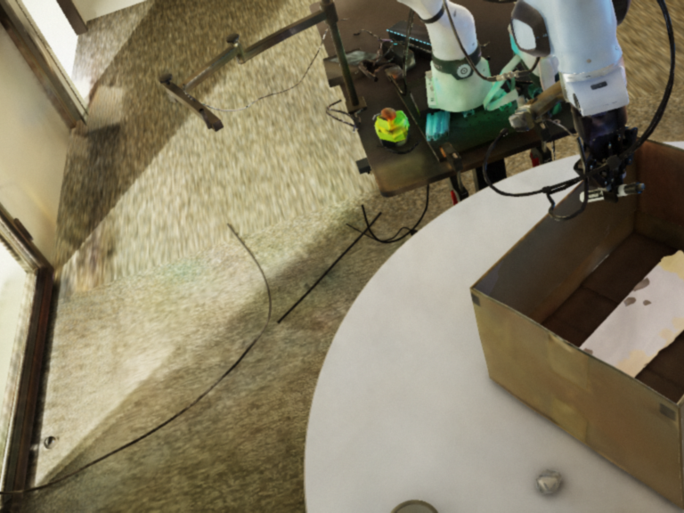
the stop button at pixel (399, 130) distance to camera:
1.8 m.
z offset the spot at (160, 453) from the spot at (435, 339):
0.9 m.
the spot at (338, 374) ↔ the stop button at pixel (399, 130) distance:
0.7 m.
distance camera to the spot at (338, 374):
1.4 m.
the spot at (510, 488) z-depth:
1.1 m.
